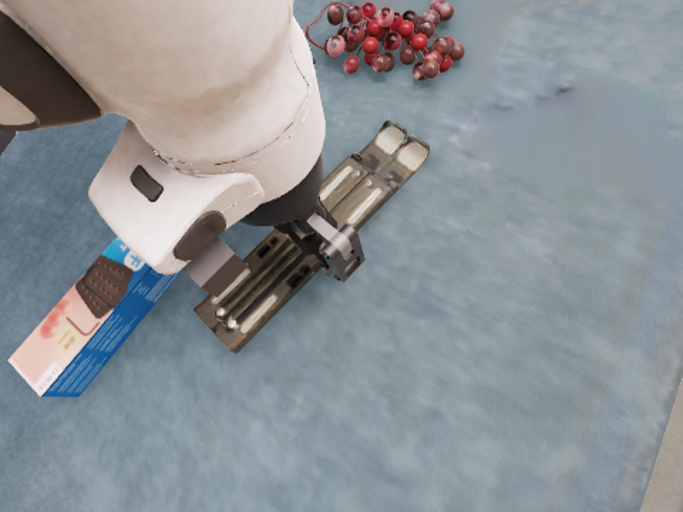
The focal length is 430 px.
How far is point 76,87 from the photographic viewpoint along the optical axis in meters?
0.147

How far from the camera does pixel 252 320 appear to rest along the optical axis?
0.377 meters

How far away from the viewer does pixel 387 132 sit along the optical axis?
0.429 m

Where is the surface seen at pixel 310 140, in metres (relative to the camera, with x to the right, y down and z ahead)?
(-0.015, -0.057, 0.213)

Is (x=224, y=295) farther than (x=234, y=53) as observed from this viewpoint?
Yes

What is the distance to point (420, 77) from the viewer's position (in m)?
0.443

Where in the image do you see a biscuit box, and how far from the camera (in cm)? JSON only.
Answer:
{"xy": [120, 293], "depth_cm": 36.4}

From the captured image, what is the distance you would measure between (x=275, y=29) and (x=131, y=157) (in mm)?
107

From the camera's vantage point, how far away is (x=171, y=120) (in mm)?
160

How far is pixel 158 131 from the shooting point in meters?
0.172

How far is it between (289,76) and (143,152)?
86mm

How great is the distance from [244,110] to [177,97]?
0.029 metres

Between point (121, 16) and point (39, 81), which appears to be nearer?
point (121, 16)

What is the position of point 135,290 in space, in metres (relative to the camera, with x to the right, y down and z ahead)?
(-0.182, 0.031, 0.370)

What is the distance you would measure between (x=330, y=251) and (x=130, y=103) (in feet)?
0.516

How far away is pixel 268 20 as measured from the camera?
13.9cm

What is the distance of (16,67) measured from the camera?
0.431 ft

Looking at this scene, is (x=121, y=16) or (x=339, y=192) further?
(x=339, y=192)
